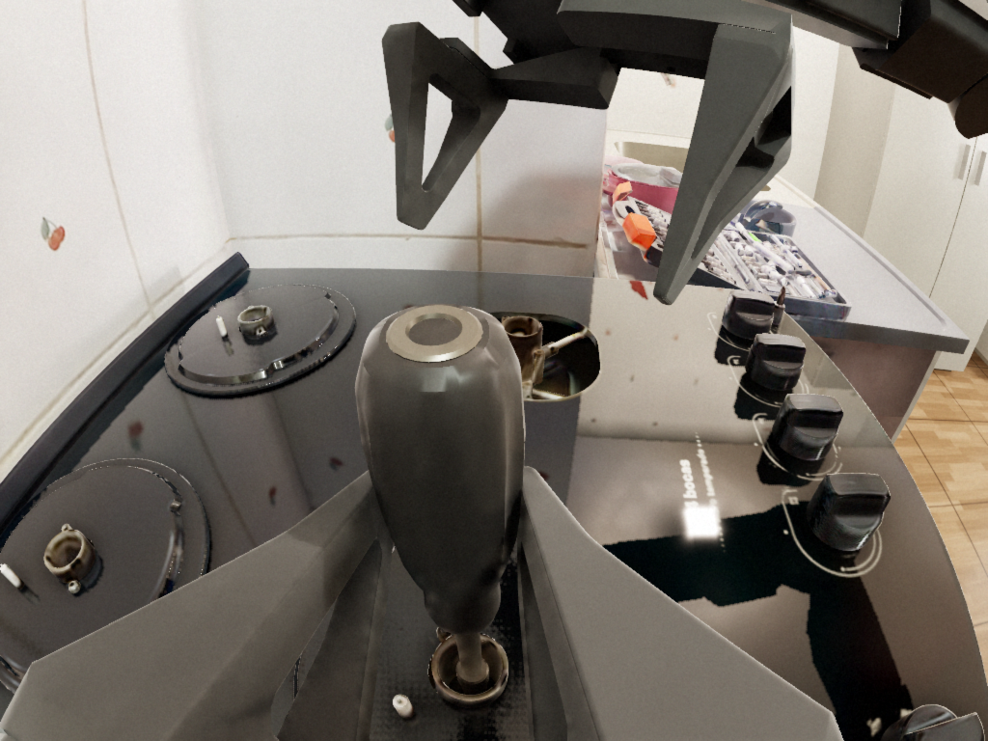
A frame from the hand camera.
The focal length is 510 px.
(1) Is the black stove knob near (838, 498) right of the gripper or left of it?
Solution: Right
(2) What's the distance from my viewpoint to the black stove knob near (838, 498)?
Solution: 20.0 centimeters
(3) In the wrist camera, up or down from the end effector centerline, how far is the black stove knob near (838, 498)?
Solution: 7.8 centimeters down
